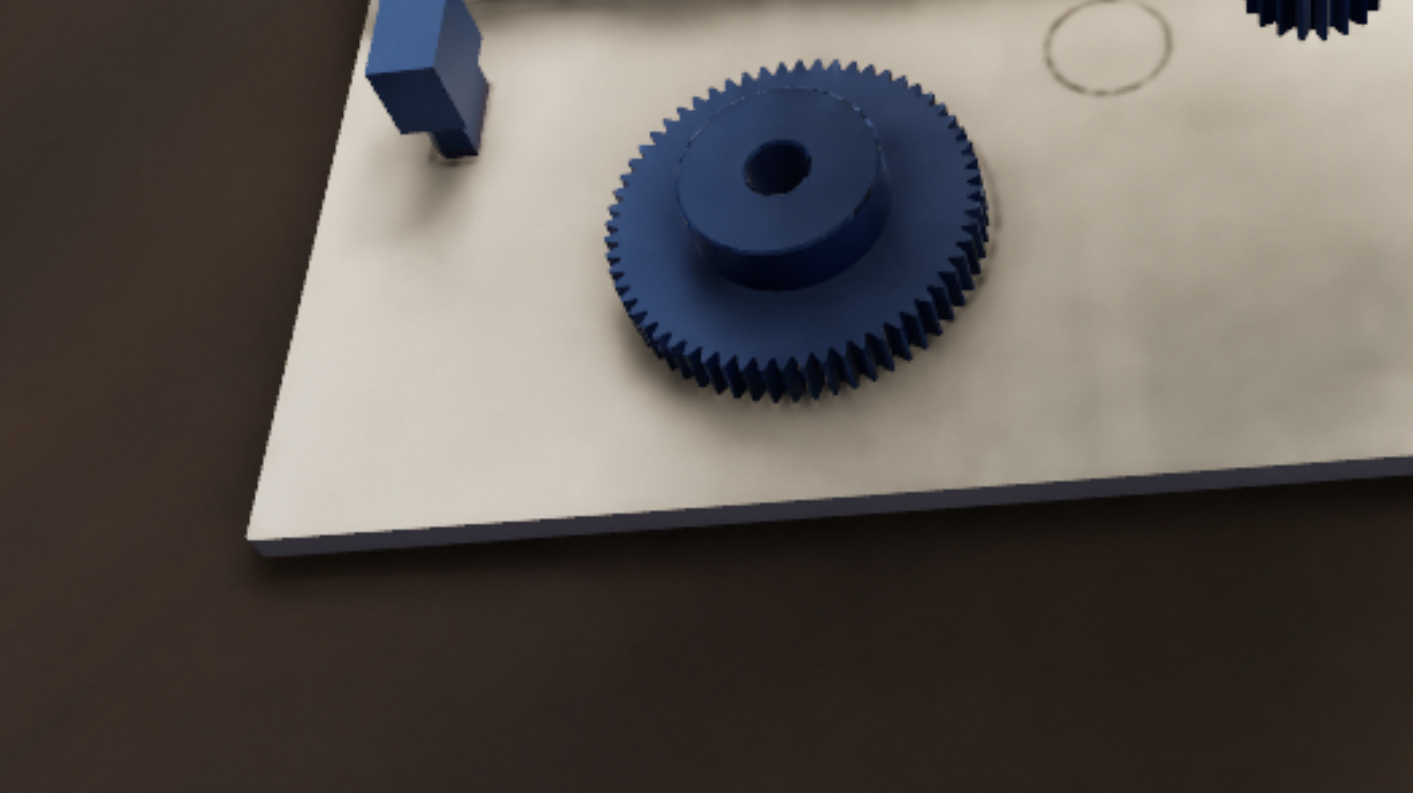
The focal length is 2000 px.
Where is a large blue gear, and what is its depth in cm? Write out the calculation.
Pixel: (715, 219)
Edge pixels: (615, 283), (982, 178)
Size in pixels = sqrt((982 - 615)**2 + (283 - 178)**2) = 382 px
Actual size ~ 6.1 cm
Depth = focal length * actual size / size in pixels = 2000 * 6.1 / 382 = 31.9 cm
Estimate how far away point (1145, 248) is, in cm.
32.4
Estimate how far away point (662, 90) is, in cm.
35.9
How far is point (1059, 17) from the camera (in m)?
0.356
